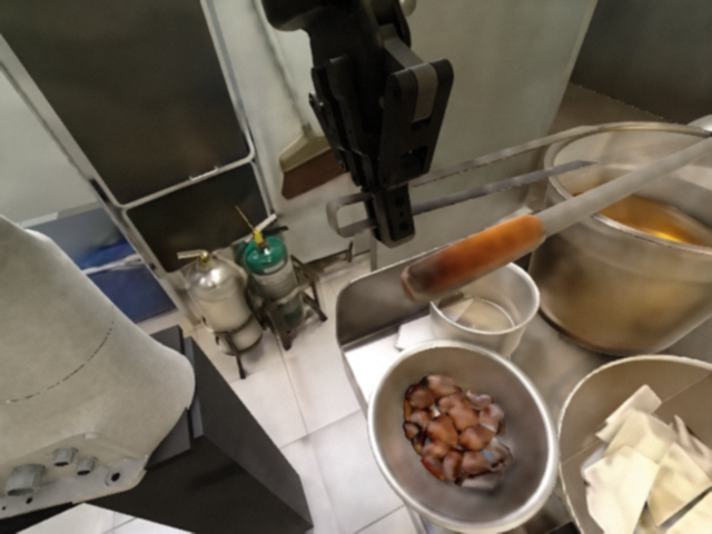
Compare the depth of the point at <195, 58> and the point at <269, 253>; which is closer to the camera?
point at <195, 58>

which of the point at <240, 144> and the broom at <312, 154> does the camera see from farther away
broom at <312, 154>

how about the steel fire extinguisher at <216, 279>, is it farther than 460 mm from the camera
Yep.

